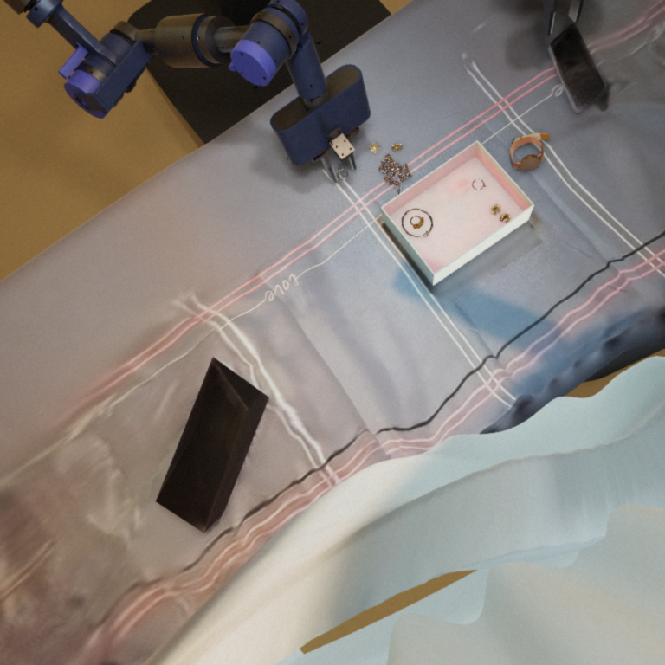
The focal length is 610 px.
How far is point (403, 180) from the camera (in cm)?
108.1
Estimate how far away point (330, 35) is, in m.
1.529
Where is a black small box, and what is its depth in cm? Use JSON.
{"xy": [204, 492], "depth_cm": 92.1}
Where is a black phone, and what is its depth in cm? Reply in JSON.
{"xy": [586, 82], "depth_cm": 106.8}
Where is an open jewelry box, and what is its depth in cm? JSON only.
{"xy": [468, 215], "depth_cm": 104.8}
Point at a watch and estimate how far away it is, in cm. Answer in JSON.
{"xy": [532, 164], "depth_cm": 104.4}
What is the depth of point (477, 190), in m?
1.056
